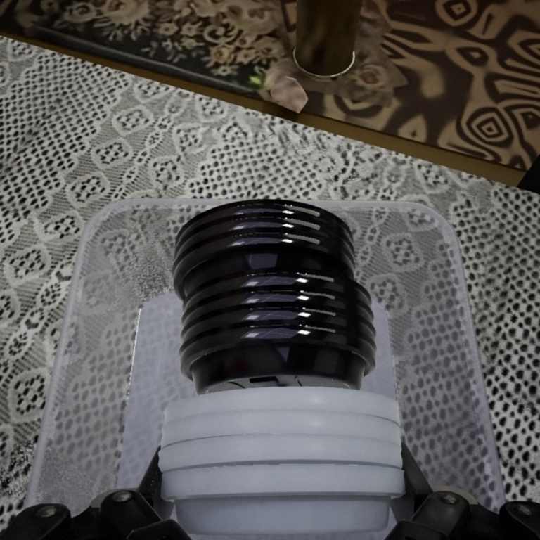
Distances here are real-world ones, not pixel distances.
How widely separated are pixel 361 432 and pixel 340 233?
0.302 feet

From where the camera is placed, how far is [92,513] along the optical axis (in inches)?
5.69

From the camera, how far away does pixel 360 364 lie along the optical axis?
0.664 feet

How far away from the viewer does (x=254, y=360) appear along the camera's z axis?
18.4 cm

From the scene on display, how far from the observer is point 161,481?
6.30 inches

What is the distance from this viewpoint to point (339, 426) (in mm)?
147

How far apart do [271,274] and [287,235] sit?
0.061 ft

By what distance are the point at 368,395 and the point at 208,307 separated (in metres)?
0.070

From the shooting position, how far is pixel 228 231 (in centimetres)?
20.3

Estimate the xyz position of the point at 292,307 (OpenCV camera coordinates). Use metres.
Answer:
(0.008, 0.014, 0.186)

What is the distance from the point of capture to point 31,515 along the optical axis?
0.440 ft

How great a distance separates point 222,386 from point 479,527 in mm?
101

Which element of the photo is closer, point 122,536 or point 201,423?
point 122,536

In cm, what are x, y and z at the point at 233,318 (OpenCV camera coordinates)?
(-1.3, 1.7, 18.7)

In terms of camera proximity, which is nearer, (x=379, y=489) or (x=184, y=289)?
(x=379, y=489)

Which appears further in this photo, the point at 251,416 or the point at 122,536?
the point at 251,416

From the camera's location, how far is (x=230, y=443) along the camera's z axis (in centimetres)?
14.4
